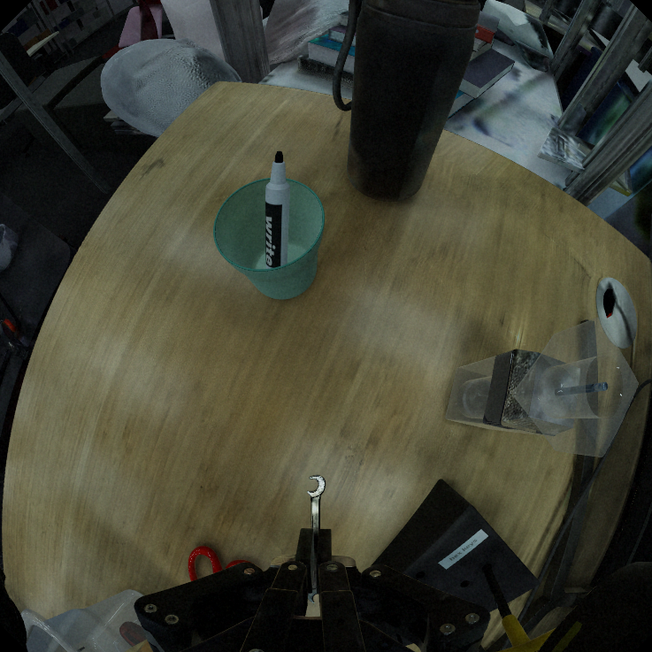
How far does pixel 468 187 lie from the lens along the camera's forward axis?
29.6cm

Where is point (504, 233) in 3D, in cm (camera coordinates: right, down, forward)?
(19.3, -10.0, 28.1)

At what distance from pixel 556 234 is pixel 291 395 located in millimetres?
350

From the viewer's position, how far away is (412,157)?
0.22m

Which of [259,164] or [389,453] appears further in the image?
[259,164]

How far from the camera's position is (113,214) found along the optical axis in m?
0.30

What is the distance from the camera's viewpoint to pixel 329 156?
307 millimetres

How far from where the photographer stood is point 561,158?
1.030ft

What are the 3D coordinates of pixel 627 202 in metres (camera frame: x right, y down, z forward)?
(0.794, -0.331, 0.475)

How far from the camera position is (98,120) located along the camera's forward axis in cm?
102.0

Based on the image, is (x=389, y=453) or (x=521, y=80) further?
(x=521, y=80)

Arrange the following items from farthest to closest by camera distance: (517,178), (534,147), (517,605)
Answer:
1. (534,147)
2. (517,178)
3. (517,605)

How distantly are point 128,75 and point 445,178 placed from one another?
0.51 meters

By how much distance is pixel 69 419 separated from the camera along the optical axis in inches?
9.40

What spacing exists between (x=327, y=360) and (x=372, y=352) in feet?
0.12

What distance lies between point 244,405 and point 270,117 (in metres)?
0.35

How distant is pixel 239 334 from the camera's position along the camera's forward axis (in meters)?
0.26
